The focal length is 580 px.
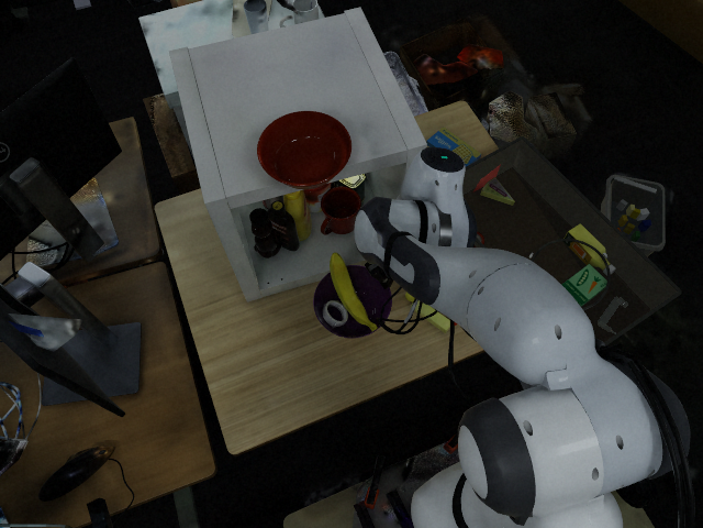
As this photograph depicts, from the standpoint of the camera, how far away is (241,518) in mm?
1923

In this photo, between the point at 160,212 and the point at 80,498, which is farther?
the point at 160,212

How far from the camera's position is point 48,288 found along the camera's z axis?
1151 millimetres

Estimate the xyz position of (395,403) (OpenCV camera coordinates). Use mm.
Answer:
(162, 505, 2095)

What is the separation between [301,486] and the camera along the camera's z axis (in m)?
1.966

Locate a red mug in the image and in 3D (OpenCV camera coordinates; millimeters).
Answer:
[337,220], at (-31, -99, 1320)

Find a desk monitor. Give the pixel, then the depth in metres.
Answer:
(75, 362), 1.130 metres

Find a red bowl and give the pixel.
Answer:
(309, 162)

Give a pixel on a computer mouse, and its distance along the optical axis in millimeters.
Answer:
[54,486], 1265 millimeters

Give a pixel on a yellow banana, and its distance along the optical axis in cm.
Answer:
(353,307), 116.0 cm

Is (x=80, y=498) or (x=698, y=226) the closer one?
(x=80, y=498)

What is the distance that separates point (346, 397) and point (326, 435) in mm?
868

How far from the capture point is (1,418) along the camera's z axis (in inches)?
53.94

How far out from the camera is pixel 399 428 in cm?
205.2

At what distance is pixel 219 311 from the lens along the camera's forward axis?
4.408ft

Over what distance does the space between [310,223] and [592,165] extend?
1715mm

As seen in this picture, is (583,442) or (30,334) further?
(30,334)

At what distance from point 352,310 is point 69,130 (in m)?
0.819

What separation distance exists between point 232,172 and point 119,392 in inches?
27.10

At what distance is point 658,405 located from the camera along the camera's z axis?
53.3 centimetres

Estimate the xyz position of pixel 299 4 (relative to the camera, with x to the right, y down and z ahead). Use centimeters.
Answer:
(-14.1, -69.8, 155.6)

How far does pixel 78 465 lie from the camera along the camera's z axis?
1261mm
